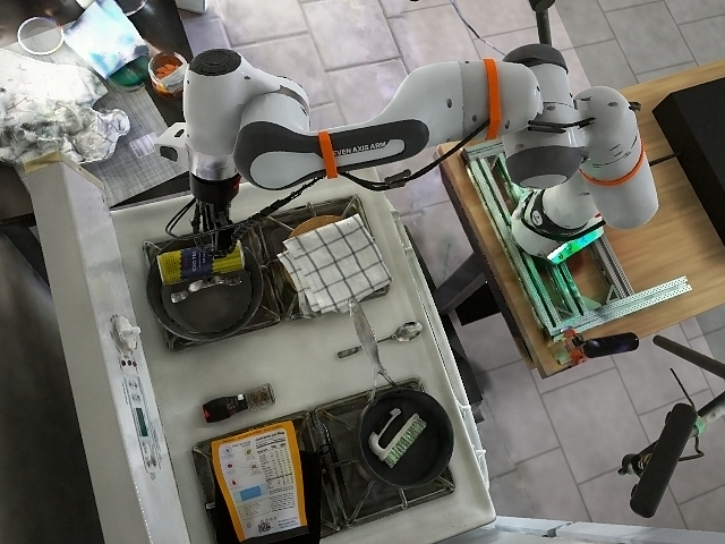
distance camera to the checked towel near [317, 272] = 1.30 metres
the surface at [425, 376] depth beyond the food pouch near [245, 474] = 0.18 metres
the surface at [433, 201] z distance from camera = 2.48 metres
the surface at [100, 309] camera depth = 1.02 metres
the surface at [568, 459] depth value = 2.27 metres
